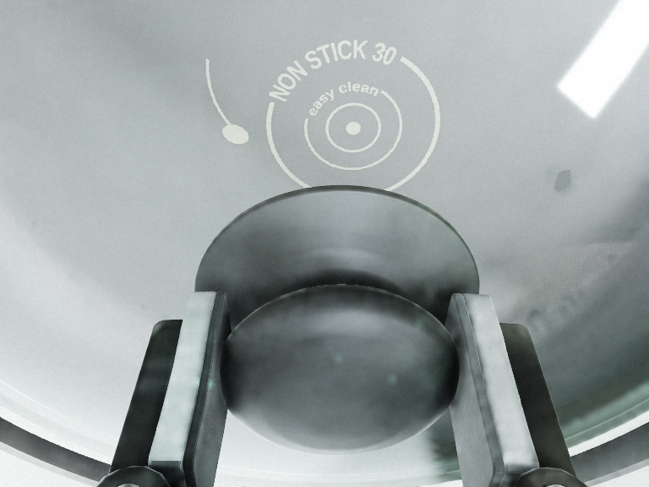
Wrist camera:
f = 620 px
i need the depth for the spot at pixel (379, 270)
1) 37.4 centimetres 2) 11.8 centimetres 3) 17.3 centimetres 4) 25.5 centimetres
2
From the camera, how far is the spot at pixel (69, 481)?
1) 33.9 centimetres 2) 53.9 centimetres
1
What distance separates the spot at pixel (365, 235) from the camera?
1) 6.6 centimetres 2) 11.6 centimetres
2
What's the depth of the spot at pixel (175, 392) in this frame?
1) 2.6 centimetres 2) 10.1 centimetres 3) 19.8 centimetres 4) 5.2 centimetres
2
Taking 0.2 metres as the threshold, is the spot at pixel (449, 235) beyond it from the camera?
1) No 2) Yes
1
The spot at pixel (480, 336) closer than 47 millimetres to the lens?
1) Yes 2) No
2
